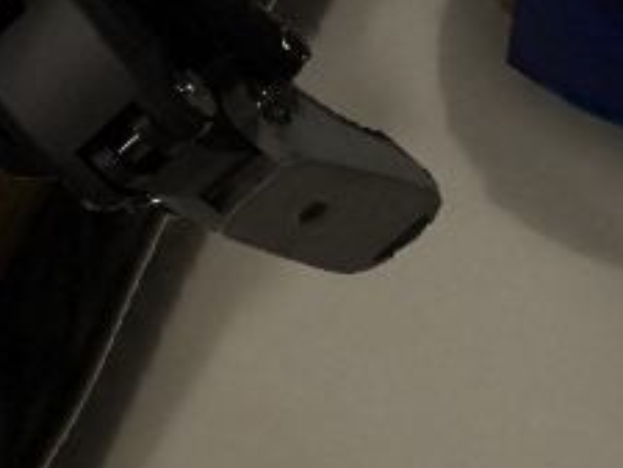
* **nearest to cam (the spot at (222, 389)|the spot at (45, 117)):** the spot at (45, 117)
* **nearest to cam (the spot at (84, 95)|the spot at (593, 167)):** the spot at (84, 95)
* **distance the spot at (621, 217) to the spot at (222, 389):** 84 mm
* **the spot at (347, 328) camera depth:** 725 mm
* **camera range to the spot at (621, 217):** 736 mm
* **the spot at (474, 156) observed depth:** 743 mm
